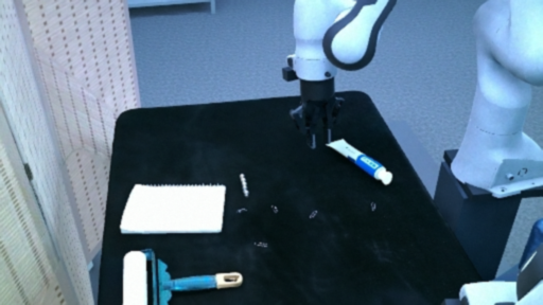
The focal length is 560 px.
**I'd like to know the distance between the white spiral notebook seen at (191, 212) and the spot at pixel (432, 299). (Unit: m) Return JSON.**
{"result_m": 0.52}

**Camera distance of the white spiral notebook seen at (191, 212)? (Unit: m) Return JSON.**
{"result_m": 1.22}

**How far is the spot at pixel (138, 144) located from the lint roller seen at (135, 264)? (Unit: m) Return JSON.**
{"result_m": 0.46}

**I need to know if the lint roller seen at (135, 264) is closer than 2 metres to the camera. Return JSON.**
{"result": true}

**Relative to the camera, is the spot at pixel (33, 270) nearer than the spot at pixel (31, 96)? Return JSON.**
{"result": true}

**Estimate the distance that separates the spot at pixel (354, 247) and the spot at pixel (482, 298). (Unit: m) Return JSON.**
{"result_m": 0.62}

